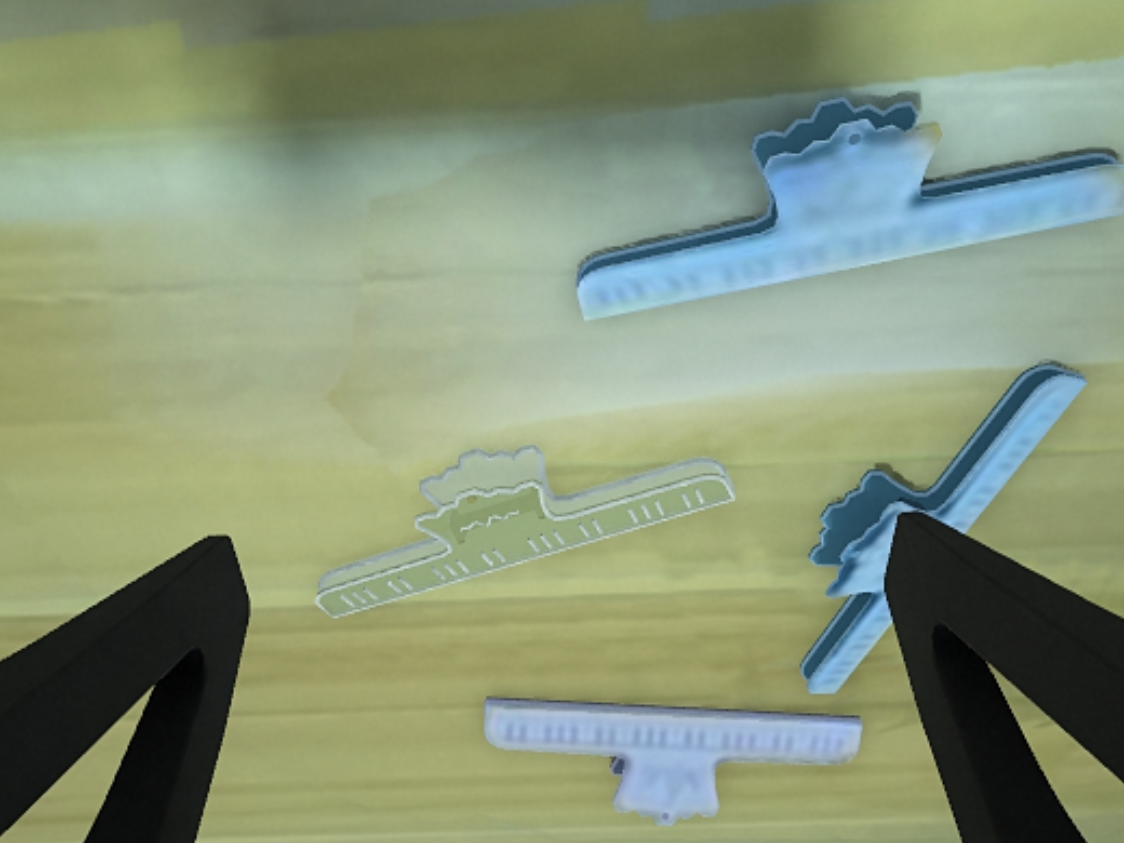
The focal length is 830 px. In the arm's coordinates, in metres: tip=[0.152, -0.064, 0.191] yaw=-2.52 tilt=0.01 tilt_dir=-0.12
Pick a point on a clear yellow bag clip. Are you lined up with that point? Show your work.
Clear yellow bag clip: pixel (476, 500)
Spot straight below the gripper: (561, 231)
Gap right in the image ≈ -0.028 m
Gap up in the image ≈ -0.077 m
Image right, in the arm's axes = (cos(yaw), sin(yaw)) = (cos(-2.52), sin(-2.52)) = (-0.813, -0.582)
Image up, in the arm's axes = (-sin(yaw), cos(yaw)) = (0.582, -0.813)
Move = gap right × image right + gap up × image up = -0.028 × (-0.813, -0.582) + (-0.077) × (0.582, -0.813) = (-0.022, 0.079) m
New position = tip + move = (0.152, -0.064) + (-0.022, 0.079) = (0.130, 0.015) m
Distance to move = √((-0.022)² + 0.079²) = 0.082 m
Lined up (within 0.02 m)? 0.082 ≥ 0.02, so no
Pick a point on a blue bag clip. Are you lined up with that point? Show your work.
Blue bag clip: pixel (969, 487)
Spot straight below the gripper: (561, 231)
Gap right in the image ≈ 0.124 m
Gap up in the image ≈ -0.085 m
Image right, in the arm's axes = (cos(yaw), sin(yaw)) = (cos(-2.52), sin(-2.52)) = (-0.813, -0.582)
Image up, in the arm's axes = (-sin(yaw), cos(yaw)) = (0.582, -0.813)
Move = gap right × image right + gap up × image up = 0.124 × (-0.813, -0.582) + (-0.085) × (0.582, -0.813) = (-0.150, -0.003) m
New position = tip + move = (0.152, -0.064) + (-0.150, -0.003) = (0.002, -0.067) m
Distance to move = √((-0.150)² + (-0.003)²) = 0.150 m
Lined up (within 0.02 m)? 0.150 ≥ 0.02, so no
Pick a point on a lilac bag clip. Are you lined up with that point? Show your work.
Lilac bag clip: pixel (649, 748)
Spot straight below the gripper: (561, 231)
Gap right in the image ≈ 0.027 m
Gap up in the image ≈ -0.208 m
Image right, in the arm's axes = (cos(yaw), sin(yaw)) = (cos(-2.52), sin(-2.52)) = (-0.813, -0.582)
Image up, in the arm's axes = (-sin(yaw), cos(yaw)) = (0.582, -0.813)
Move = gap right × image right + gap up × image up = 0.027 × (-0.813, -0.582) + (-0.208) × (0.582, -0.813) = (-0.143, 0.153) m
New position = tip + move = (0.152, -0.064) + (-0.143, 0.153) = (0.009, 0.089) m
Distance to move = √((-0.143)² + 0.153²) = 0.209 m
Lined up (within 0.02 m)? 0.209 ≥ 0.02, so no
